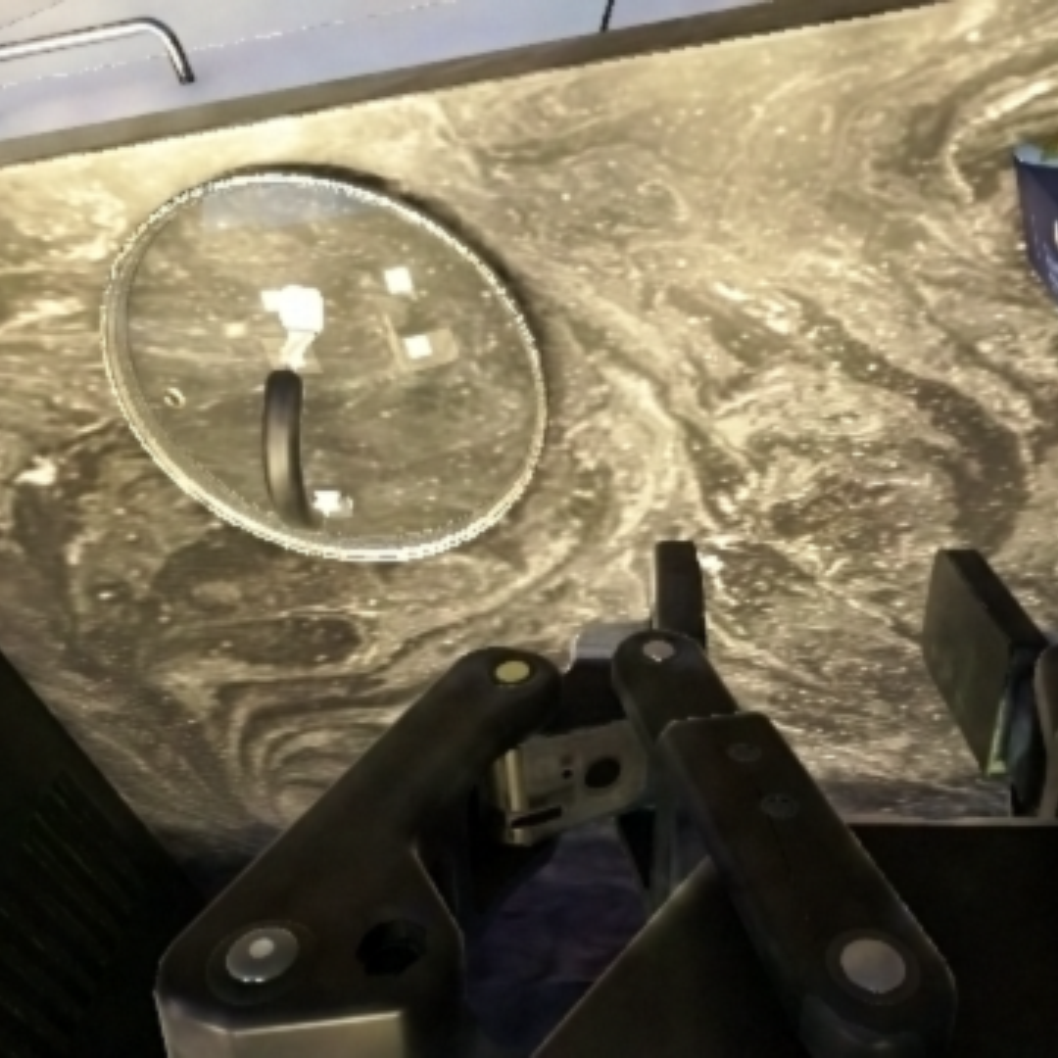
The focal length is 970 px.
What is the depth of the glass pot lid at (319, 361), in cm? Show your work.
Real size ≈ 16.4 cm
Edge pixels: (115, 260), (534, 469)
Size in pixels = √((534 − 115)² + (469 − 260)²) = 468 px
Distance from the camera = focal length × real size / size in pixels = 970 × 16.4 / 468 = 34.0 cm
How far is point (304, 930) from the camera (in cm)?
8.0
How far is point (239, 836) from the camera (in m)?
0.584
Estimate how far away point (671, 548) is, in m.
0.162
